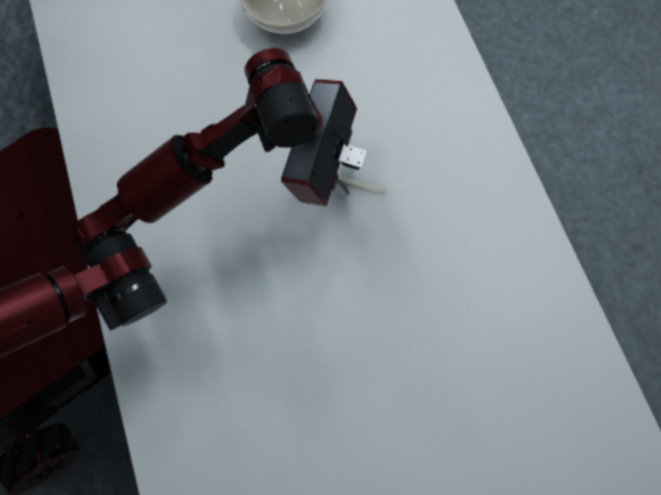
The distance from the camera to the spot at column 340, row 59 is 111.6 centimeters.
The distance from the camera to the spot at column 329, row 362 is 98.1 centimeters.
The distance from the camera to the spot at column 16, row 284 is 78.5 centimeters.
